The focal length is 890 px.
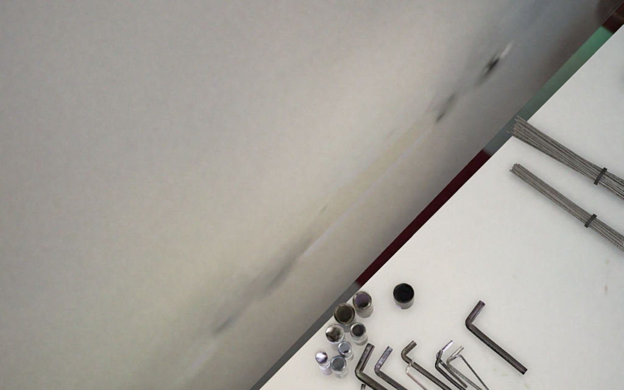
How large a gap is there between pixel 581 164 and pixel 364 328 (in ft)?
1.04

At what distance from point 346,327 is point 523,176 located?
272 millimetres

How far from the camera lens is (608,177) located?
40.21 inches

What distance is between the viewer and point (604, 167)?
3.351 ft

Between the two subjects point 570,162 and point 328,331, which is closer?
point 328,331

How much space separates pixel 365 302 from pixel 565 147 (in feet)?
0.96

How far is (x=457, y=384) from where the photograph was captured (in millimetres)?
959

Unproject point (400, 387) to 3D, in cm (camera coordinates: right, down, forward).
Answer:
(9.5, 20.7, 96.2)

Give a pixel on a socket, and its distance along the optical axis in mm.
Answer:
[337,330], 954 mm

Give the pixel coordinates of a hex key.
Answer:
(492, 344)

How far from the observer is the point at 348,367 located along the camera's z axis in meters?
0.97

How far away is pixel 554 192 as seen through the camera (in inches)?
40.12

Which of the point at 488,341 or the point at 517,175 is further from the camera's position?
the point at 517,175

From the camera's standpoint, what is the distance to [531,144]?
3.474 ft

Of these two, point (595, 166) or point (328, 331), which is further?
point (595, 166)

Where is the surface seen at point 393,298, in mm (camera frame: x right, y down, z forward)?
(91, 115, 987)

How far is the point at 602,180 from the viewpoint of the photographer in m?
1.02

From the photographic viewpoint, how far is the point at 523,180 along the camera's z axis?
3.398 ft

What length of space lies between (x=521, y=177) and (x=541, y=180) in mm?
24
